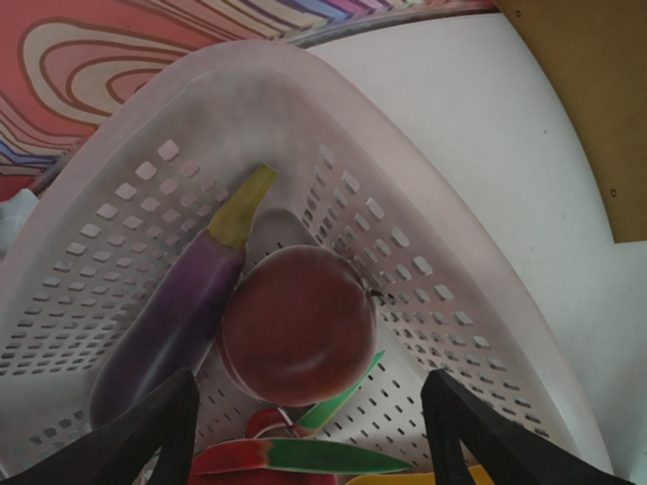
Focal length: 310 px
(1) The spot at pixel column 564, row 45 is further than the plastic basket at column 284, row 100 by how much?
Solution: About 62 mm.
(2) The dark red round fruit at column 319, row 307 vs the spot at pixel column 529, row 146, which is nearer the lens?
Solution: The dark red round fruit at column 319, row 307.
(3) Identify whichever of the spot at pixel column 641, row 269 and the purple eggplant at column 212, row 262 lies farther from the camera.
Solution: The spot at pixel column 641, row 269.
